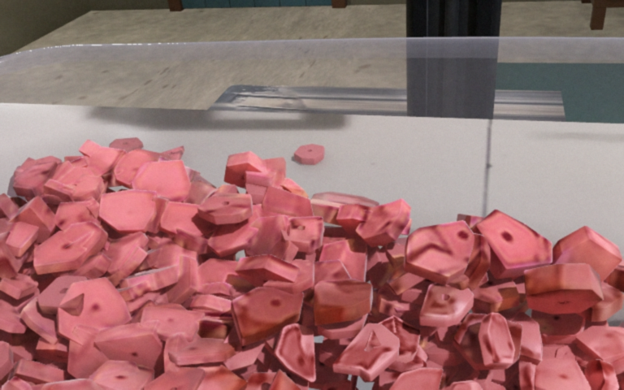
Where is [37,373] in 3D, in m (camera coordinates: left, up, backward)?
(0.071, -0.046, -0.156)

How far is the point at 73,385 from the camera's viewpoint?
13.6 centimetres

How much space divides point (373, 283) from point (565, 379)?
56mm

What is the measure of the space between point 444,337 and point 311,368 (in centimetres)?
3.9

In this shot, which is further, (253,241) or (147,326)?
(253,241)

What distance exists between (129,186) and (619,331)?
149 mm

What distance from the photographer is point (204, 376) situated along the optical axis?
0.142m

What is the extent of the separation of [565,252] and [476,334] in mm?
32

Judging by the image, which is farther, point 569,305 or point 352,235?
point 352,235

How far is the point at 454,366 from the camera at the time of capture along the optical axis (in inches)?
6.25

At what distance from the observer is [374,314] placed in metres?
0.167

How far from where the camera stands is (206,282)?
0.563 ft

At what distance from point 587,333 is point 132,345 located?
12.2 cm

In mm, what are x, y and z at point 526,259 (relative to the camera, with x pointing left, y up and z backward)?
(-56, -17, -156)

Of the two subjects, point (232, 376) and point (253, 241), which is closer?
point (232, 376)

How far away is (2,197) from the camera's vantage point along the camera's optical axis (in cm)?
17.7

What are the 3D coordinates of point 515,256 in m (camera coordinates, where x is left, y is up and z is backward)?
(-0.053, -0.016, -0.156)

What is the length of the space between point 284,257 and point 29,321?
68mm

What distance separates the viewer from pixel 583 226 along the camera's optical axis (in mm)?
158

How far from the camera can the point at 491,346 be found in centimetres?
14.2

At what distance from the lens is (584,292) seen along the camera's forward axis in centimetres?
14.4
